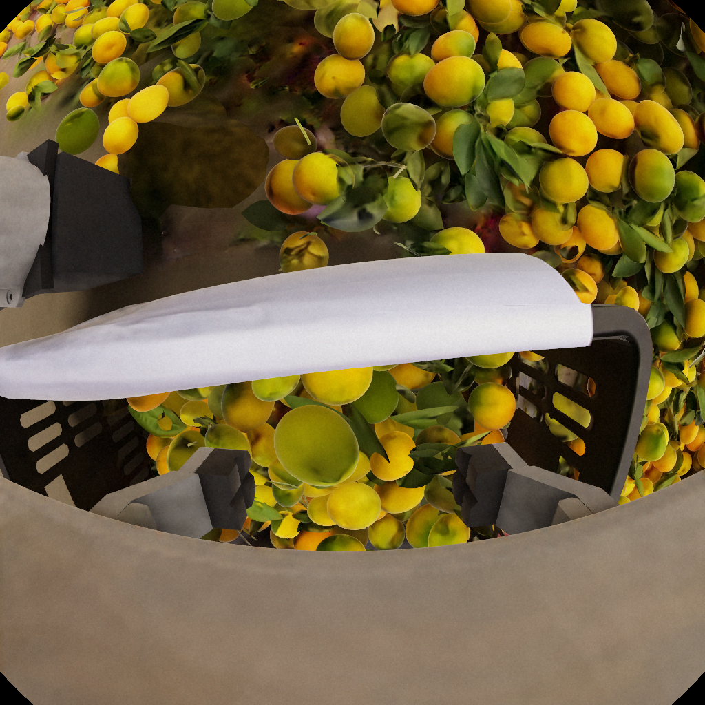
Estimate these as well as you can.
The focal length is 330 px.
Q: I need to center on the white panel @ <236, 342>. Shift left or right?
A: With respect to the fingers, the white panel @ <236, 342> is located on the left.
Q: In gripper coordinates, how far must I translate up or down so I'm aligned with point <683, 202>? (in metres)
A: The up/down move of the end effector in its own frame that lines it up with point <683, 202> is 0.173 metres up.
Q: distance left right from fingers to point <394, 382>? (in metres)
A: To line the gripper up with point <394, 382>, it needs to move 0.040 metres right.
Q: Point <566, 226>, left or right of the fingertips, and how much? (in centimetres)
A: Centering the tool tip on point <566, 226> calls for a sideways translation of 24.6 centimetres right.
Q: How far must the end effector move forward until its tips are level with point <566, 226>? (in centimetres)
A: Point <566, 226> lies ahead of the gripper tips, along the gripper axis, by 24.3 centimetres.
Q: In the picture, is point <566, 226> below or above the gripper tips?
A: In the picture, point <566, 226> is above the gripper tips.
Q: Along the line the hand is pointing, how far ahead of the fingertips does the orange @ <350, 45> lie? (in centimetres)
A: Ignoring sideways offset, the orange @ <350, 45> is ahead of the fingertips along the tool axis by 18.5 centimetres.
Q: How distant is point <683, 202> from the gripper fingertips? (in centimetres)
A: The Euclidean distance from the gripper fingertips to point <683, 202> is 42.1 centimetres.
